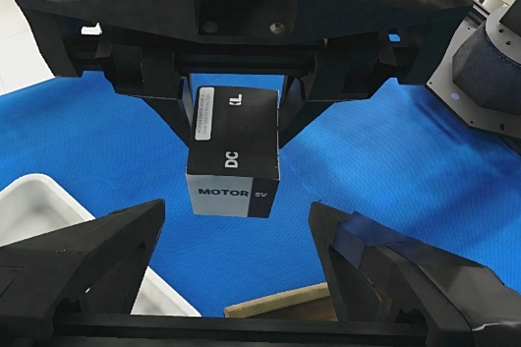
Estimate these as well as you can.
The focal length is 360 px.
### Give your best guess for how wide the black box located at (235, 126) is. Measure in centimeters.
4.7 centimeters

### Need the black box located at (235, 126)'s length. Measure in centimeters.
7.7 centimeters

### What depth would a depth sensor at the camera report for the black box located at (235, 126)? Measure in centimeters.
18.9 centimeters

